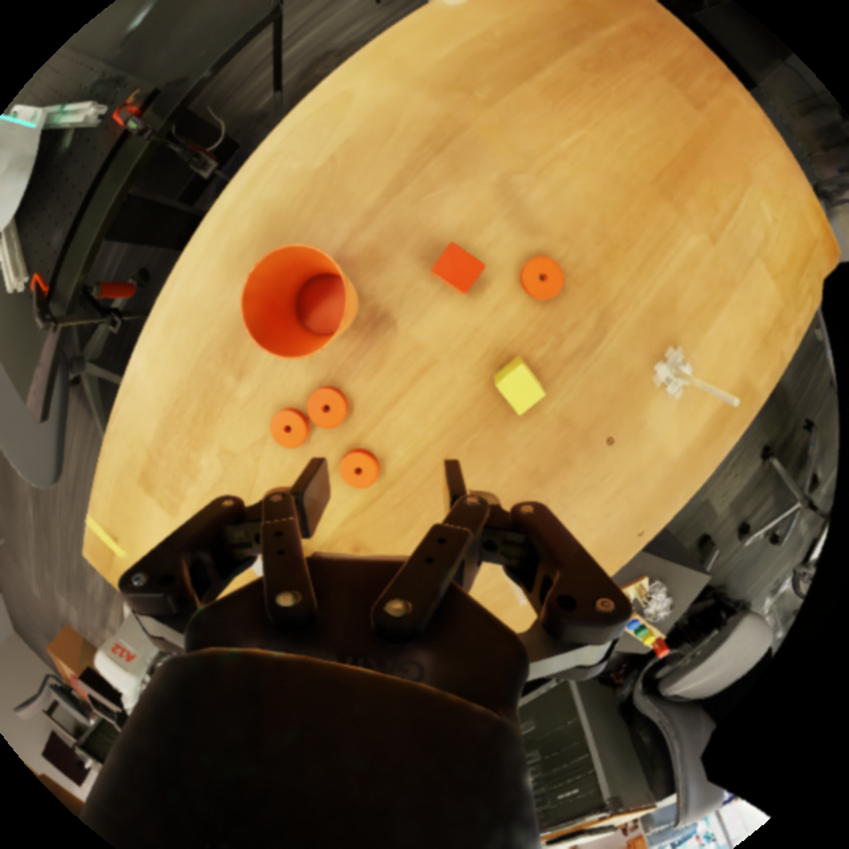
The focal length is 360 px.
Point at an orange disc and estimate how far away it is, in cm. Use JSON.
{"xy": [289, 441], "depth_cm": 31.9}
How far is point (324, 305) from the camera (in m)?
0.290
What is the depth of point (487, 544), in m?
0.119
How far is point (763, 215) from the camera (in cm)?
24.2
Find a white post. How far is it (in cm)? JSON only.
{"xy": [678, 372], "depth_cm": 29.2}
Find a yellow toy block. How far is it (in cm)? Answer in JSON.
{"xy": [515, 385], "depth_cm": 28.3}
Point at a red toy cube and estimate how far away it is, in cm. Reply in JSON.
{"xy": [451, 269], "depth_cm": 25.3}
